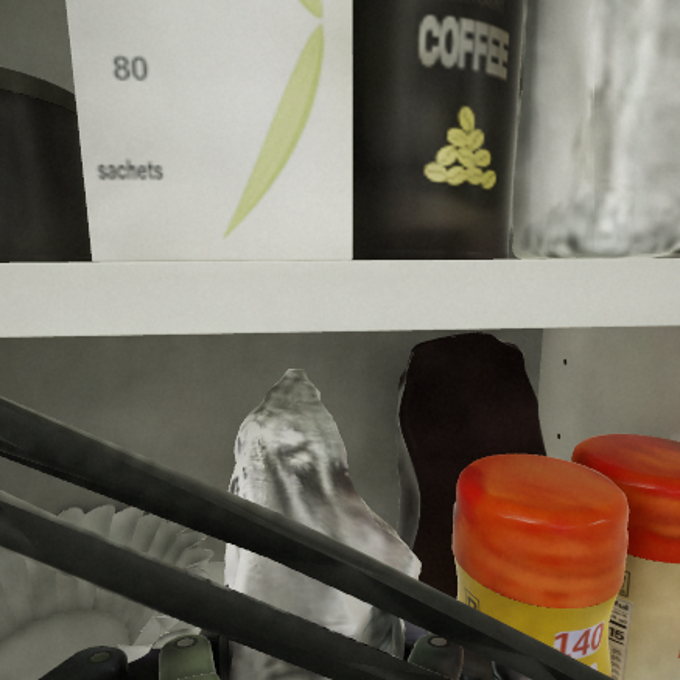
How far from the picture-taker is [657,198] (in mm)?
261

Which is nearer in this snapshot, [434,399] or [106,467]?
[106,467]

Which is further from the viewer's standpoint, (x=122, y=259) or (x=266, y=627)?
(x=122, y=259)

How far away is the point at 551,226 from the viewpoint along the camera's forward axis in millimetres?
300

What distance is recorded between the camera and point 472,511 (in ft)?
0.695

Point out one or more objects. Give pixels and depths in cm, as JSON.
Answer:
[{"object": "silver bag", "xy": [641, 181], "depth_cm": 25.9}]

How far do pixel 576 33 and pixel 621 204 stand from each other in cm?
9.1

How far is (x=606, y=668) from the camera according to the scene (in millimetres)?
212

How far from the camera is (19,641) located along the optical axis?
1.155ft

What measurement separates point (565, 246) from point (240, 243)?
0.594 ft

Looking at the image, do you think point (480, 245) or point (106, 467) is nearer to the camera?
point (106, 467)

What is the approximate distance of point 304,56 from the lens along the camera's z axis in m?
0.221

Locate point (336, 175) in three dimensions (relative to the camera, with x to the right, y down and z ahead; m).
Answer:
(-0.001, -0.073, 0.229)

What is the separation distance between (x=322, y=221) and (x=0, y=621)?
0.382 meters

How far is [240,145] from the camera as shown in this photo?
224mm

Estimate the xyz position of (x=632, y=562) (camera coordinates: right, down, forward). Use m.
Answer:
(0.138, 0.105, 0.231)

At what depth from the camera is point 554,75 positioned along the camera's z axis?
11.59 inches

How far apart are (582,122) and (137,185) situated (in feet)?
0.726
